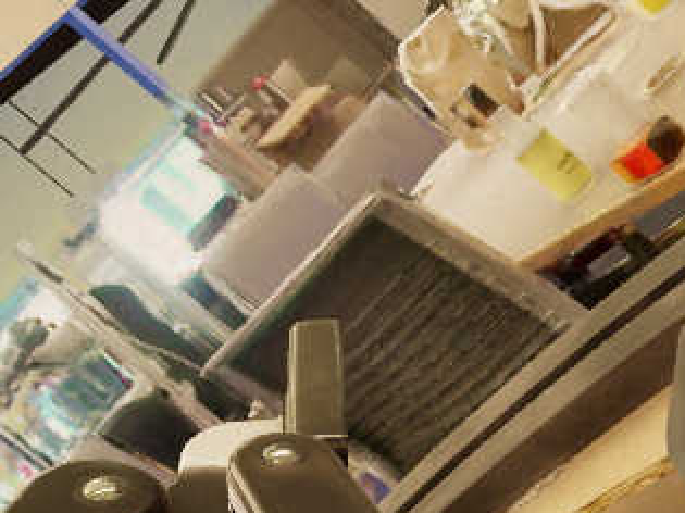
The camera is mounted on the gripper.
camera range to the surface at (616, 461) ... 39.9 cm
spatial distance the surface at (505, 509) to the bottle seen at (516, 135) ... 125.0 cm
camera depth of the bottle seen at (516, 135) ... 164.4 cm
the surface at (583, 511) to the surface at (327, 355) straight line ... 28.3 cm
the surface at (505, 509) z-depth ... 44.4 cm
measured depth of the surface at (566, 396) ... 42.7 cm
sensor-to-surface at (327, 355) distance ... 14.2 cm
